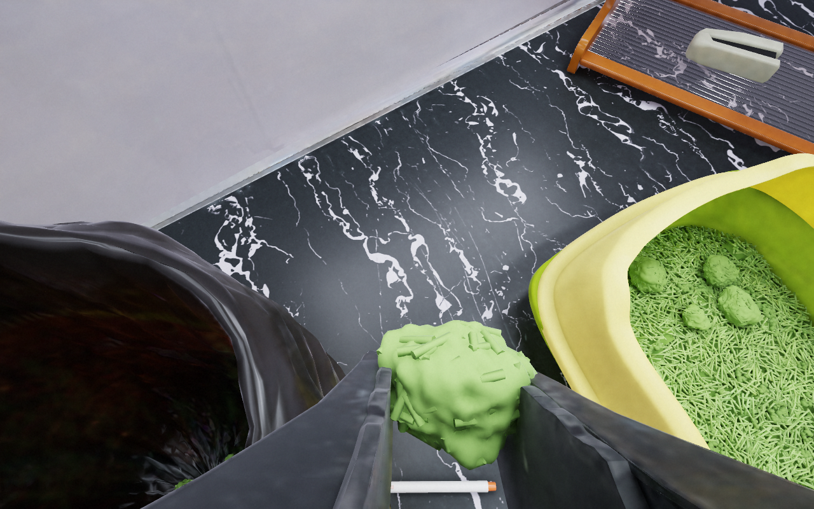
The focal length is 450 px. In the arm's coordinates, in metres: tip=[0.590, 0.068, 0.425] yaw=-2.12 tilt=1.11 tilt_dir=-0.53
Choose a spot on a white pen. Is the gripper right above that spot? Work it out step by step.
White pen: at (473, 486)
Where the gripper would land: (428, 427)
Offset right in the picture: about 0.039 m
Offset up in the picture: about -0.049 m
Picture right, in the arm's axes = (cos(yaw), sin(yaw)) = (cos(-2.12), sin(-2.12)) = (-0.522, -0.853)
Picture up, in the arm's axes = (-sin(yaw), cos(yaw)) = (0.853, -0.522)
Move = offset right * picture right + offset up * picture up = 0.039 * (-0.522, -0.853) + (-0.049) * (0.853, -0.522) = (-0.062, -0.008) m
Goal = tip + move = (0.590, 0.068) + (-0.062, -0.008) = (0.528, 0.060) m
Length of the move = sqrt((-0.062)^2 + (-0.008)^2) = 0.063 m
Lined up (within 0.02 m)? 0.063 >= 0.02, so no
